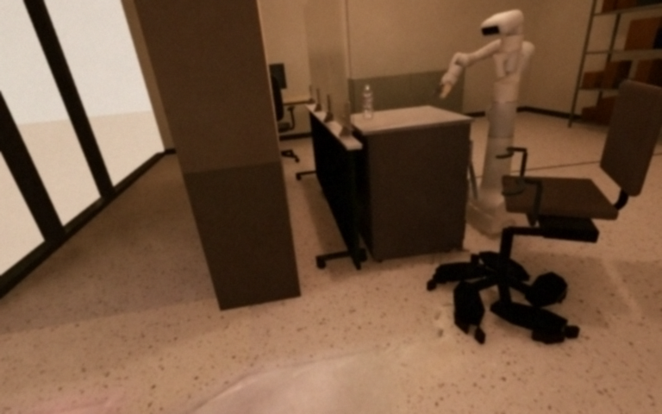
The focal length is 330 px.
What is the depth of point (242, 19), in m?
1.319
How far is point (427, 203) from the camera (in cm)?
192.5
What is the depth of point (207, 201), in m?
1.581
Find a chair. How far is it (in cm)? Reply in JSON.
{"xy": [638, 109], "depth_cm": 139.0}
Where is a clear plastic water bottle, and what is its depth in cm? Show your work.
Position in the image: (369, 108)
Edges: (368, 87), (368, 119)
Apparent size = 119 - 87 = 32 px
True size ≈ 18.2 cm
Distance = focal length * true size / apparent size = 330 * 18.2 / 32 = 187.7 cm
